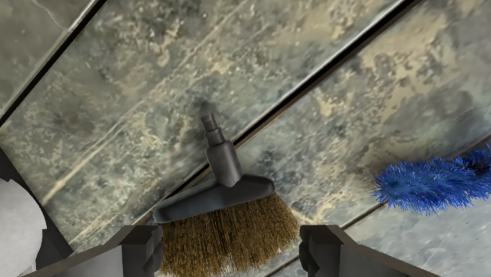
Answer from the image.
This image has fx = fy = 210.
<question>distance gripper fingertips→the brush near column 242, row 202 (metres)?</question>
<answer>It measures 0.133 metres.</answer>
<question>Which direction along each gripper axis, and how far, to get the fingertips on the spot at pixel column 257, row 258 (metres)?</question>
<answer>Head 0.028 metres right, 0.090 metres down and 0.119 metres forward.</answer>
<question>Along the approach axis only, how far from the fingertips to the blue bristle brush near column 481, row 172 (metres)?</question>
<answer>0.111 metres ahead.</answer>
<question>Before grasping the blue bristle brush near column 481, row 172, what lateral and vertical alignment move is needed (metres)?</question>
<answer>That's 0.244 metres right and 0.004 metres up.</answer>
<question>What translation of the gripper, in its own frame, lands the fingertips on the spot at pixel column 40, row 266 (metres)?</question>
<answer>You'd move 0.259 metres left, 0.141 metres down and 0.177 metres forward.</answer>
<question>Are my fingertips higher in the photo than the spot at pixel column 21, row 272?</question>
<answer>Yes.</answer>
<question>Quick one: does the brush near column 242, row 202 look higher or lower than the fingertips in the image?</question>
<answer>The brush near column 242, row 202 is higher in the image.</answer>
